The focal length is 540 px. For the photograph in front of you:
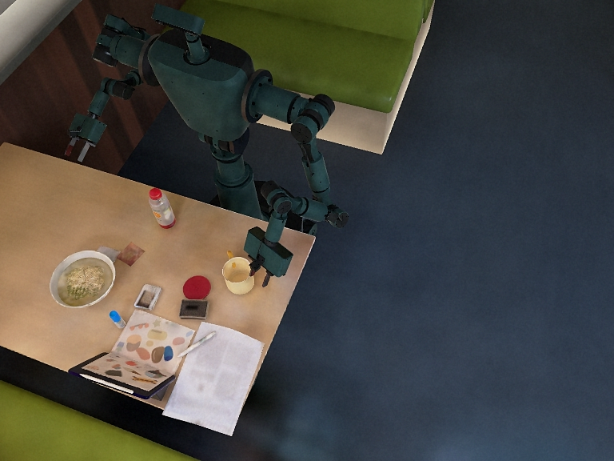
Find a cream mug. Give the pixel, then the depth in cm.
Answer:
(239,277), 182.0 cm

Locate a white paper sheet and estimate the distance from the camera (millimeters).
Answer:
(209, 384), 1628 millimeters

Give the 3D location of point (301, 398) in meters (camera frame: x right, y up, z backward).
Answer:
(-0.023, -0.730, -2.336)

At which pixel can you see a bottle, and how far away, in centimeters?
(157, 208), 182.1 centimeters

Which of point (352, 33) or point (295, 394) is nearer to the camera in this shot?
point (295, 394)

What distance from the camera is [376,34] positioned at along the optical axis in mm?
2945

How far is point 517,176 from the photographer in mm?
2967

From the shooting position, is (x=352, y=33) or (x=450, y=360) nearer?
(x=450, y=360)

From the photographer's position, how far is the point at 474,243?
107.89 inches

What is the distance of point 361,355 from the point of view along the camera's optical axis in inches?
95.87

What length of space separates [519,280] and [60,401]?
2188 mm

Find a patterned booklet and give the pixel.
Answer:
(146,353)

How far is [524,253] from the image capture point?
106.42 inches

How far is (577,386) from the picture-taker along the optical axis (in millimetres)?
2338

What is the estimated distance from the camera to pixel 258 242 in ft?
5.22

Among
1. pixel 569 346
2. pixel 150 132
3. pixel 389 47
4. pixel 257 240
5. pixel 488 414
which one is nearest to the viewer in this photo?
pixel 257 240

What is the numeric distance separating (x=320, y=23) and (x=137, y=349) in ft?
6.90

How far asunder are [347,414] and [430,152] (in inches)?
61.00

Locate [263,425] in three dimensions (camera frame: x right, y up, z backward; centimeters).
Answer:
(-18.5, -82.5, -228.0)

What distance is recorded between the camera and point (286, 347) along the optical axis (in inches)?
97.01

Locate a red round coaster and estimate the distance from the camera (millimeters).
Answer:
(203,286), 1805 millimeters

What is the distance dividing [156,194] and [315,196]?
20.99 inches

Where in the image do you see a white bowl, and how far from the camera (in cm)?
(85,258), 179.1 cm
